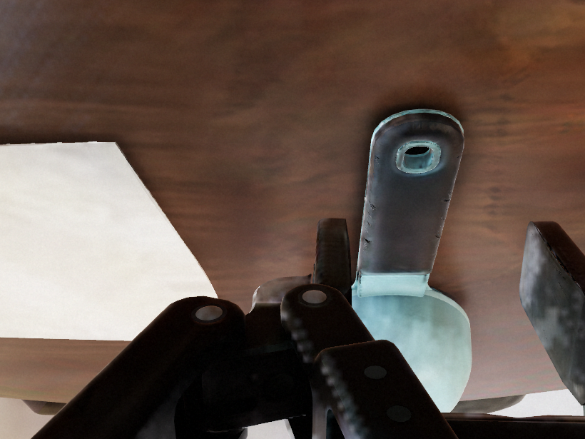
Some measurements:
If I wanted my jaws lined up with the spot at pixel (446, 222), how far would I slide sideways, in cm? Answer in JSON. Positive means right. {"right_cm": 1.0}
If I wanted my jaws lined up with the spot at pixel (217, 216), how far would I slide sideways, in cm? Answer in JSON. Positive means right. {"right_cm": -5.8}
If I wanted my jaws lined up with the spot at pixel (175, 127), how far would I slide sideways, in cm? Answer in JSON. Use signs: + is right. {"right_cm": -6.4}
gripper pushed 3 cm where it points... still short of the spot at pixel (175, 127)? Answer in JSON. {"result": false}
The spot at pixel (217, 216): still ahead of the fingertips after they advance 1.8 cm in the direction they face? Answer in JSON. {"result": true}
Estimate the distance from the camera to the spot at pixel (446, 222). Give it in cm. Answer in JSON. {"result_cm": 20.7}
